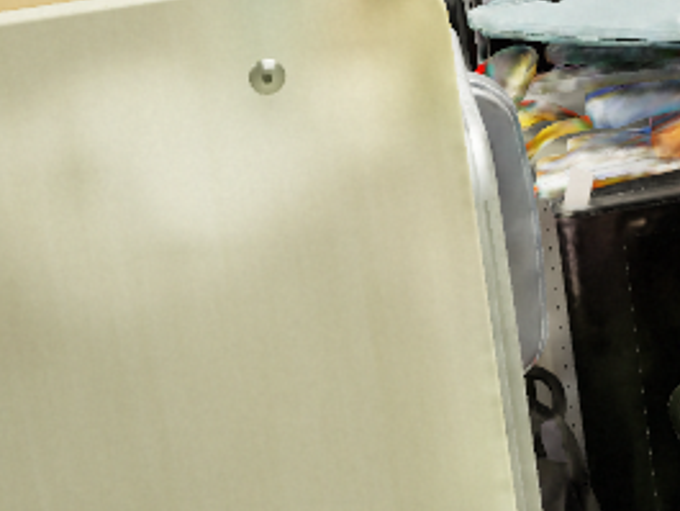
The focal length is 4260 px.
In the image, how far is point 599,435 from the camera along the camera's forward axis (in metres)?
2.833

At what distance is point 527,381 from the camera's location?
3.096 m

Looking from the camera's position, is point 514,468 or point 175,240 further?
point 514,468

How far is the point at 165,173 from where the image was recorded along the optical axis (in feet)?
3.730

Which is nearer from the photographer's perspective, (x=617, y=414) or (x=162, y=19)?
(x=162, y=19)

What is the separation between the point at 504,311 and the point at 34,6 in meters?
0.159

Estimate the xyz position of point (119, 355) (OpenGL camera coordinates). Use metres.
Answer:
(-0.060, -0.027, -1.152)

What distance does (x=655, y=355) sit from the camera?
113.62 inches

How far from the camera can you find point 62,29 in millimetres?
1123

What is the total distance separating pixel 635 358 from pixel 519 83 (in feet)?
0.654

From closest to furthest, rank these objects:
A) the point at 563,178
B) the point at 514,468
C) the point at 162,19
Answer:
the point at 162,19 < the point at 514,468 < the point at 563,178

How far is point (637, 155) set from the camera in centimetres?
281.3

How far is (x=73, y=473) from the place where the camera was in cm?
116.2

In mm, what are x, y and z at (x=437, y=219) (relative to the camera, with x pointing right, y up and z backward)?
(26, 10, -1145)

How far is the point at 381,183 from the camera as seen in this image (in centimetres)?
114.1

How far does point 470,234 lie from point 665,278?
1.733 metres

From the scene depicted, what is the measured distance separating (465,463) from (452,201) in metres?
0.075

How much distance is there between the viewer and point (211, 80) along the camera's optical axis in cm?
112.9

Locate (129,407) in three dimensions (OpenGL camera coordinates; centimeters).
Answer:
(-5.7, -4.1, -115.7)

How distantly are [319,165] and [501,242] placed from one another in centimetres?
8.8

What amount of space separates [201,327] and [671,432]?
1.775 meters

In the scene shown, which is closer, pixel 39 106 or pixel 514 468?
pixel 39 106

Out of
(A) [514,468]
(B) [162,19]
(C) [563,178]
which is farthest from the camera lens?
(C) [563,178]
